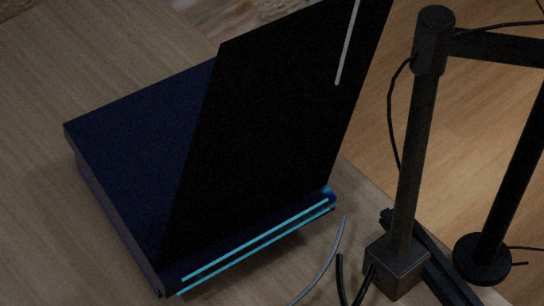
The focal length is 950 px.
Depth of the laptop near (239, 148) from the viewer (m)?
1.01 meters
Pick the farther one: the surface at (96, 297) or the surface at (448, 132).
the surface at (448, 132)
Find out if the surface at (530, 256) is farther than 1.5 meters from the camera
yep
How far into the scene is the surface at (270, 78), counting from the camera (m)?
0.98 meters
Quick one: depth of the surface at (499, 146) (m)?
2.24 meters
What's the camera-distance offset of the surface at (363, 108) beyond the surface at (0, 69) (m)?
1.01 meters
